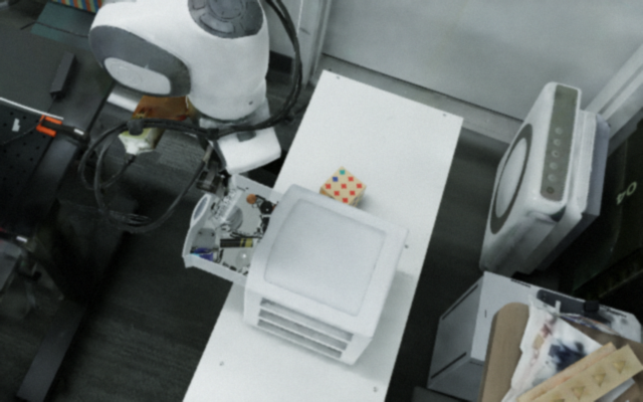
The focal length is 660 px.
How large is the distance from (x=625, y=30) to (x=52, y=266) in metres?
1.619

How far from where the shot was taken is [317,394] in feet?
3.402

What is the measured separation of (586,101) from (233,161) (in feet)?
5.607

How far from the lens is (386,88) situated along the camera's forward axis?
2.331m

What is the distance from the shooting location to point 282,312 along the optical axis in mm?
963

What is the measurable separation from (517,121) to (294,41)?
174.1 cm

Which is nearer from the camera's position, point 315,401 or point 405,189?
point 315,401

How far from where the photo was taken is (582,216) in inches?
66.87

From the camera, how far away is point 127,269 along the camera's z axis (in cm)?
195.3

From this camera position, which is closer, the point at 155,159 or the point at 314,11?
the point at 314,11

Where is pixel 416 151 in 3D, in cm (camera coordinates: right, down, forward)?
(18.1, -9.5, 125.8)

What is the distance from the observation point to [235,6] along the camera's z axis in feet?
2.020

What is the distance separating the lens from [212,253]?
98.3cm

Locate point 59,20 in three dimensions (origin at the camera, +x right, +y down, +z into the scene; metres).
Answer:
(-0.822, -0.567, 2.073)

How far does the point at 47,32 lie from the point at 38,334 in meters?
0.919

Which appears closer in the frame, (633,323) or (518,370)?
(518,370)

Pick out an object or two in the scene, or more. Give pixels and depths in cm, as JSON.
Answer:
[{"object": "dark grey rectangular block", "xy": [60, 78], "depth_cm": 126.1}, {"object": "air purifier", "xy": [557, 201], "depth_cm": 165.6}]

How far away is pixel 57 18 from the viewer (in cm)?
207.5
